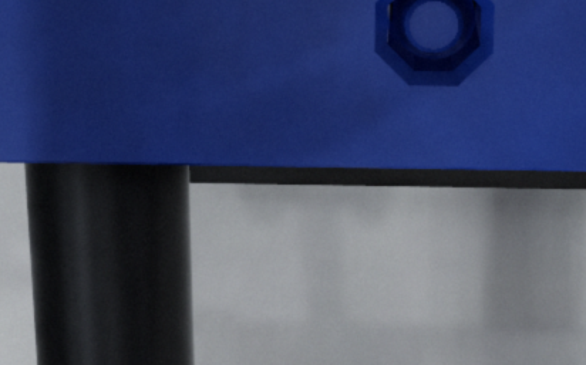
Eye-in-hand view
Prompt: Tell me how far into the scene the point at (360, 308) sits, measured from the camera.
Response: 21.8 centimetres from the camera.

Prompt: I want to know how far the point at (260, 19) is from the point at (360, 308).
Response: Just about 11.3 centimetres.

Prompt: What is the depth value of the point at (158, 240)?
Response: Depth: 12.5 centimetres.

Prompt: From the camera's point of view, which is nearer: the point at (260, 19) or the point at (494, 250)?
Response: The nearer one is the point at (260, 19).

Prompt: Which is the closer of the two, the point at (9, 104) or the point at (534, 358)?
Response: The point at (9, 104) is in front.

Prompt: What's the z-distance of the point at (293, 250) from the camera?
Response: I'd estimate 21.6 centimetres.

